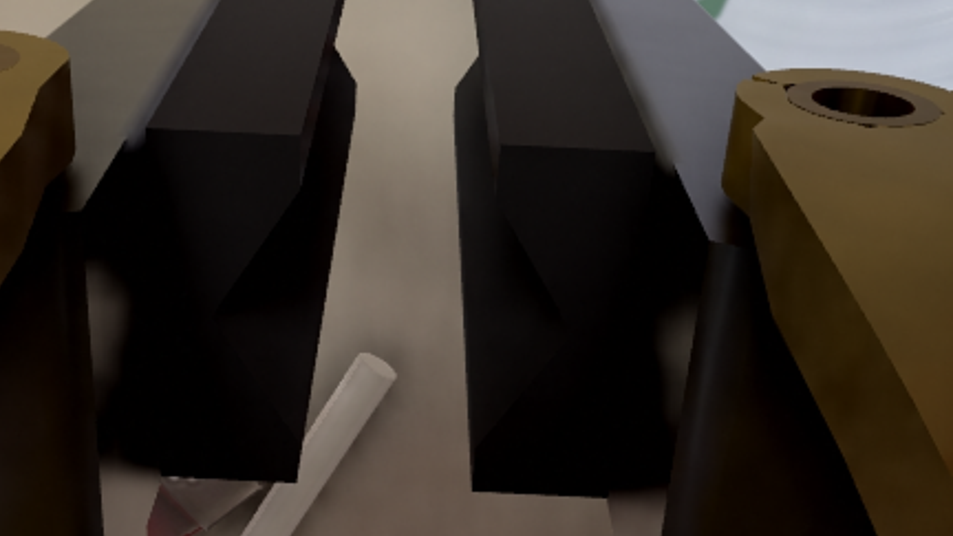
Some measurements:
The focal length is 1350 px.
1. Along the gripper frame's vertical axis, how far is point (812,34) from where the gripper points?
0.017 metres down.
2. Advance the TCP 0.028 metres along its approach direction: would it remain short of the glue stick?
Yes.
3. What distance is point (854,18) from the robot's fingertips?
Approximately 0.089 metres.
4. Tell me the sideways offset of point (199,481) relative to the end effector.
0.033 metres left.
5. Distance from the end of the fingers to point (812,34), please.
Approximately 0.084 metres.
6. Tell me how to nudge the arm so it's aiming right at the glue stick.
0.009 metres left; 0.073 metres down.
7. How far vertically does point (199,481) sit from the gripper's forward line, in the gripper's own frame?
0.086 metres down.
